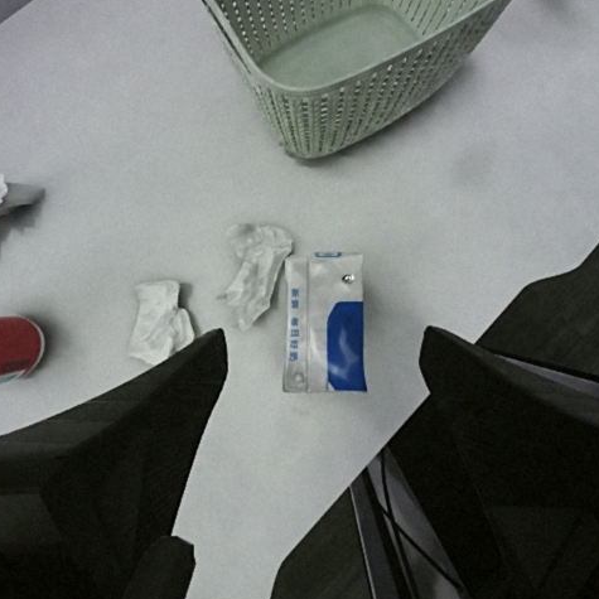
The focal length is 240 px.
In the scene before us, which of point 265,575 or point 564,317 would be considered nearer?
point 265,575

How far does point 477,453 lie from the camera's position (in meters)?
0.073

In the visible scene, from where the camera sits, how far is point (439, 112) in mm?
211

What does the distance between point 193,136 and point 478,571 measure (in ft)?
1.805

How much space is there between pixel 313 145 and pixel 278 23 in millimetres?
143

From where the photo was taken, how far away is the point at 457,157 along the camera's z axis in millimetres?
210

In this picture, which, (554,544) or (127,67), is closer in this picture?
(554,544)

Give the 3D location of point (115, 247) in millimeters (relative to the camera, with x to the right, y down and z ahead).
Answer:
(-172, -54, 227)

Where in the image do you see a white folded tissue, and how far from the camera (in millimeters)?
(151, 336), 208 millimeters

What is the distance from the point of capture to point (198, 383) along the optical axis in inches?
3.35

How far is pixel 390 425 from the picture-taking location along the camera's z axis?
0.216m

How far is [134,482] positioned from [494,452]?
0.286 ft

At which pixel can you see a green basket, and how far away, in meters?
(357, 52), 0.210 meters

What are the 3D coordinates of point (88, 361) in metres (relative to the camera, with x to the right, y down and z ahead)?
(-0.185, 0.049, 0.228)

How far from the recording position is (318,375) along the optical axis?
0.114 meters

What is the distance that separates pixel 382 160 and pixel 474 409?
225mm

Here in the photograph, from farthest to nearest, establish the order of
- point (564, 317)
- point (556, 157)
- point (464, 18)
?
point (564, 317) → point (556, 157) → point (464, 18)

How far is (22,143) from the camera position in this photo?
0.232m

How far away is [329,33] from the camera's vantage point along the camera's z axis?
214 millimetres
